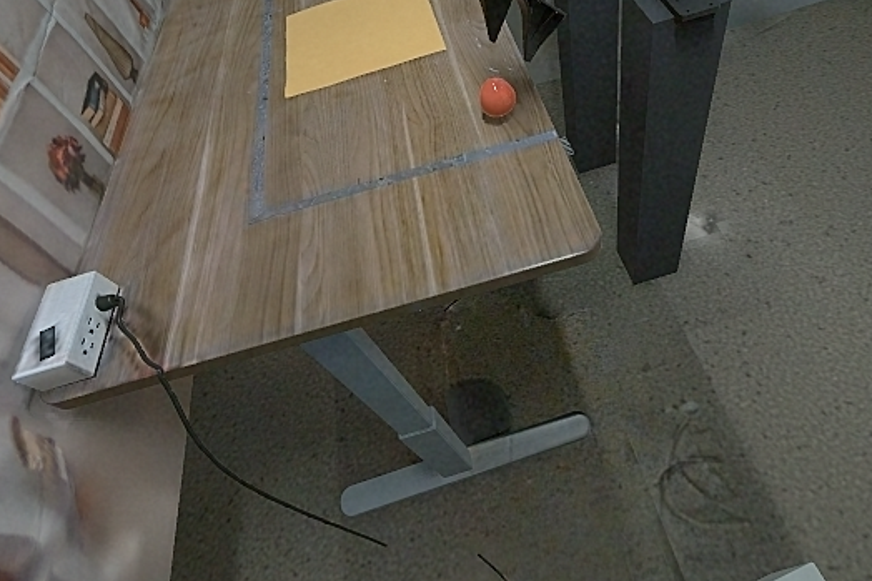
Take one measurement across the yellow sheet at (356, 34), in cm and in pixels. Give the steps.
Physical span ~ 30.1 cm
Edge pixels: (286, 57), (432, 11)
Apparent span = sqrt((432 - 286)**2 + (57 - 11)**2) = 153 px
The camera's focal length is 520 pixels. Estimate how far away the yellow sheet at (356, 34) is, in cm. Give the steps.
Distance from the camera = focal length * physical span / apparent span = 520 * 30.1 / 153 = 102.3 cm
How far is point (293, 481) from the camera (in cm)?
140.2
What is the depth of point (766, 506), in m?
1.19
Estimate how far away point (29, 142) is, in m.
0.72
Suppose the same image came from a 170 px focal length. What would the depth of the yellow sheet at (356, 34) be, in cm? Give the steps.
Distance from the camera = focal length * physical span / apparent span = 170 * 30.1 / 153 = 33.4 cm
